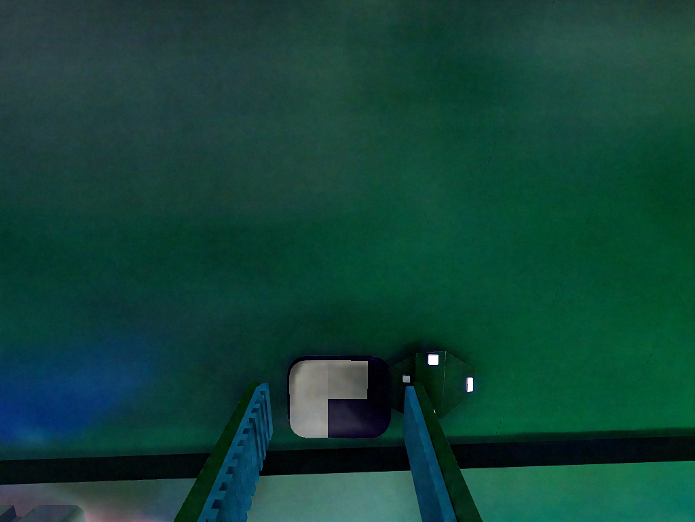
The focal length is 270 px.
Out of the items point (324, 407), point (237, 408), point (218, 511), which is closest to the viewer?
point (218, 511)

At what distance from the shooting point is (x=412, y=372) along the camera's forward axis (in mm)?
112

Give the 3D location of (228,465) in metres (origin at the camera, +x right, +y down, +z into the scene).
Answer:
(-0.033, 0.056, 0.075)

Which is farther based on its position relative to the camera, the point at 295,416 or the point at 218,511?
the point at 295,416

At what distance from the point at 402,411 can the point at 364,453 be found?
0.025 m

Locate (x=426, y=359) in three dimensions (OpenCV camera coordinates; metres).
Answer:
(0.032, 0.040, 0.110)

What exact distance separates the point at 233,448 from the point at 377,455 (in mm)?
64

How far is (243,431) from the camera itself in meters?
0.085

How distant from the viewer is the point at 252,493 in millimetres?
88

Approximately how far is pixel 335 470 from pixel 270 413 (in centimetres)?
3.4

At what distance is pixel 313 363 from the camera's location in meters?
0.114

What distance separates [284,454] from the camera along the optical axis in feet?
0.386

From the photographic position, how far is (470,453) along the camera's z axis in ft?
0.373

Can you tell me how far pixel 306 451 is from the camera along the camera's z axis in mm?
119

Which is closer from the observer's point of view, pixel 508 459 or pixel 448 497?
pixel 448 497

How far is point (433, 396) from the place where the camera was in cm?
11.1

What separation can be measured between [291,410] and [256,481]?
0.027 m
